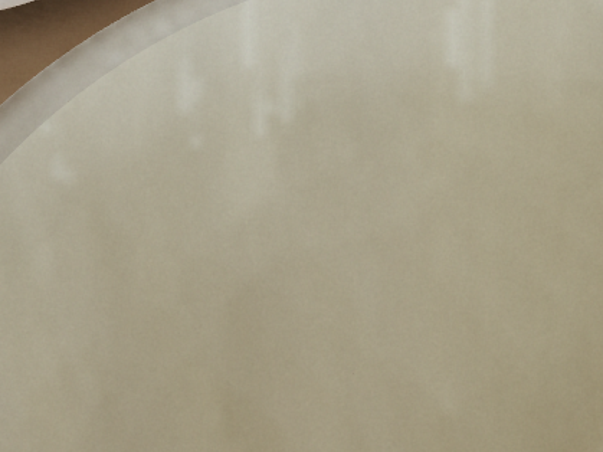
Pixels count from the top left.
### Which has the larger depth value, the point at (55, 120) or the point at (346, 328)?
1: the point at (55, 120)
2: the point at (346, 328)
2

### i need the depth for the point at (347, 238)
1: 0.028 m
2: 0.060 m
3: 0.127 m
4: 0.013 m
3

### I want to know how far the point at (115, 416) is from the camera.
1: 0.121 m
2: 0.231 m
1

